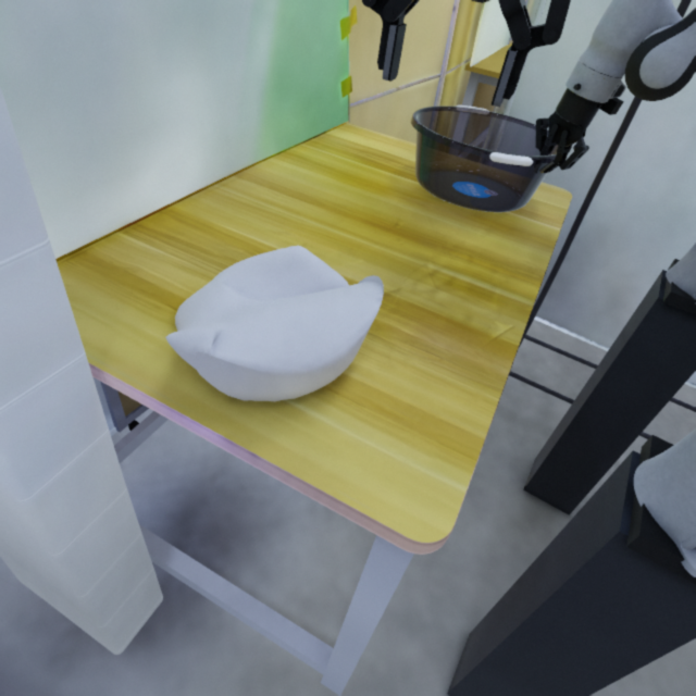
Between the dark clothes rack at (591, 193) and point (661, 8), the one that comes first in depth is point (661, 8).
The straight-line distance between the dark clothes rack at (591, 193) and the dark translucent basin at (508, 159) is 461 mm.
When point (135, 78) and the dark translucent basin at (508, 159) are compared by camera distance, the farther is the dark translucent basin at (508, 159).
